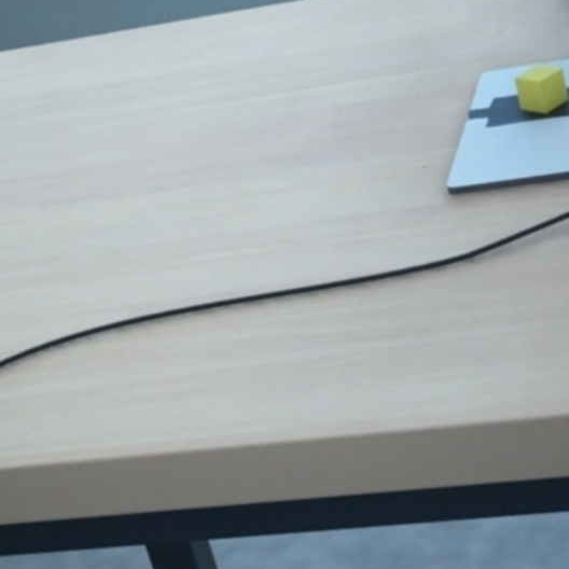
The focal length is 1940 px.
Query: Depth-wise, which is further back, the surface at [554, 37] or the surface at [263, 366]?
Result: the surface at [554, 37]
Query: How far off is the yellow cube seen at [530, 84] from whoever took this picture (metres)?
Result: 1.38 m
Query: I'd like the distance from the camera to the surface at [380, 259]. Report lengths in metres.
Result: 1.25 m
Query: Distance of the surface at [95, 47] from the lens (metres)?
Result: 1.80 m
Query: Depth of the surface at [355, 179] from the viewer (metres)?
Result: 1.38 m
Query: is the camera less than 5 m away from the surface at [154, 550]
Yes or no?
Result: yes
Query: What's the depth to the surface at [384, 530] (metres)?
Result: 2.33 m
